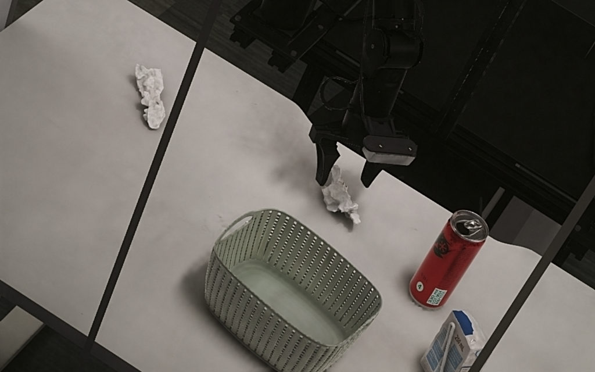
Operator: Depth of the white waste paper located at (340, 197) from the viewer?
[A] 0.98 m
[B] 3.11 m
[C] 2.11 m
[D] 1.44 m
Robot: C
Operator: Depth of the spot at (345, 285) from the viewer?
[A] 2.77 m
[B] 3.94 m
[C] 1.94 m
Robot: C
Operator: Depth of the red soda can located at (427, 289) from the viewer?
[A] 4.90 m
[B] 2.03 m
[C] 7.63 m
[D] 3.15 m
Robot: B
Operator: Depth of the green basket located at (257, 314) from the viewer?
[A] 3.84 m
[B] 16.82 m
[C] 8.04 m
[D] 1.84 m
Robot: D
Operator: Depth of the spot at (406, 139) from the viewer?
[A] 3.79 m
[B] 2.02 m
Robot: B
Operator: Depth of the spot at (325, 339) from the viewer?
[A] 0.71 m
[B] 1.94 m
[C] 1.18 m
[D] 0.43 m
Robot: B
